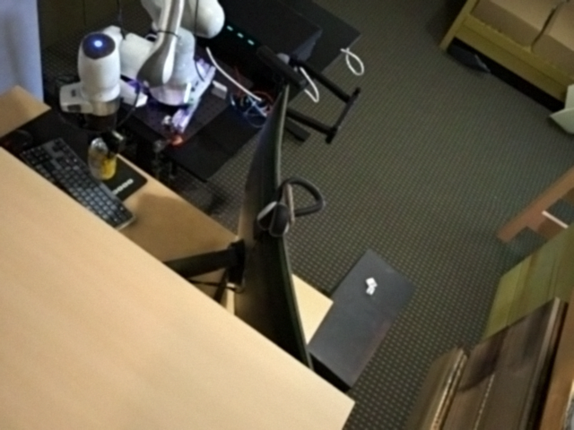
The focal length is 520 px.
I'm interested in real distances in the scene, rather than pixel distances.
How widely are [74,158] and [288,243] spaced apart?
4.067 feet

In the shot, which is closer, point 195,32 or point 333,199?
point 195,32

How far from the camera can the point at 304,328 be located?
1.462 metres

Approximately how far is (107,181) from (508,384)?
55.91 inches

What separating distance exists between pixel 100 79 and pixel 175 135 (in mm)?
625

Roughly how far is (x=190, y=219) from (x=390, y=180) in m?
1.688

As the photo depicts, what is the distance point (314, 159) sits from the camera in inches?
114.34

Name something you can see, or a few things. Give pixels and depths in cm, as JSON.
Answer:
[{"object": "black computer monitor", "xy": [281, 324], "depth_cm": 87.3}]

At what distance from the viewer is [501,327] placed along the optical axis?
2401 millimetres

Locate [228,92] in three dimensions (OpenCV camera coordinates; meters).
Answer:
(-0.220, -0.458, 1.933)

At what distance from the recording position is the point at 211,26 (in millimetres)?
1491

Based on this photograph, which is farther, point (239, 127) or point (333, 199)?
point (333, 199)

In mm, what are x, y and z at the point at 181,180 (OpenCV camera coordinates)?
(-526, -172, 2582)

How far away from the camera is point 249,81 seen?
1.998 metres

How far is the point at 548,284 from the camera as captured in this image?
2.214 metres

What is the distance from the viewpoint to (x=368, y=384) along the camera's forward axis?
225.4 centimetres

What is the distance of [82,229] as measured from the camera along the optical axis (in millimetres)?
605

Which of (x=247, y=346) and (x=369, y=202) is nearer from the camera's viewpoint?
(x=247, y=346)
